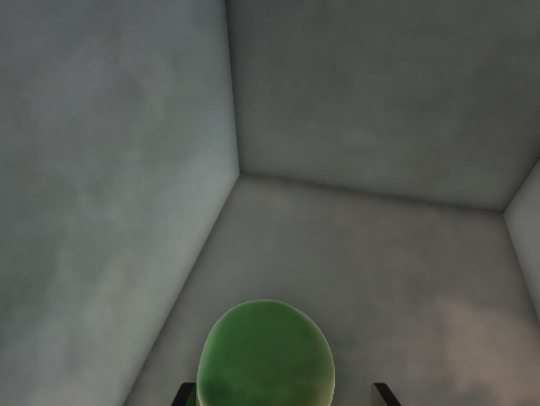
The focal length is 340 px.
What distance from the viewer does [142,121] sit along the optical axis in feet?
0.536

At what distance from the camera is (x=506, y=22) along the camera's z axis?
0.675 feet

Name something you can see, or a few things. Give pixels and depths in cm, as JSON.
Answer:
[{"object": "green toy food", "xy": [278, 384], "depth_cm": 14.5}]

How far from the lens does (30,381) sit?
121mm

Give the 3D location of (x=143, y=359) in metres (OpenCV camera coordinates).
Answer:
(-0.076, 0.094, 0.203)

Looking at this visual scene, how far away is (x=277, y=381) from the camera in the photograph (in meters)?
0.146

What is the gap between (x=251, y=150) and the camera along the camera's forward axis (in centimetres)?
31.6

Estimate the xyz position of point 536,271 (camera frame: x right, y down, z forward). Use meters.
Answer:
(0.184, 0.048, 0.235)

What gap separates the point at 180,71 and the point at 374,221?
0.628 feet

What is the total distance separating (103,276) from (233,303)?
0.101 m

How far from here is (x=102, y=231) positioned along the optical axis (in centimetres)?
14.7

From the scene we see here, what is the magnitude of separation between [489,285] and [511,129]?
113 mm

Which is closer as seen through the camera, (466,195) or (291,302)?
(291,302)

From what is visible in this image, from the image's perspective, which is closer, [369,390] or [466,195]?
[369,390]

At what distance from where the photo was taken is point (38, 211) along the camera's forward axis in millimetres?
113

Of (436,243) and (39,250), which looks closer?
(39,250)

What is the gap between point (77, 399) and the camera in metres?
0.149

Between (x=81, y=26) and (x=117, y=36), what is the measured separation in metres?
0.019
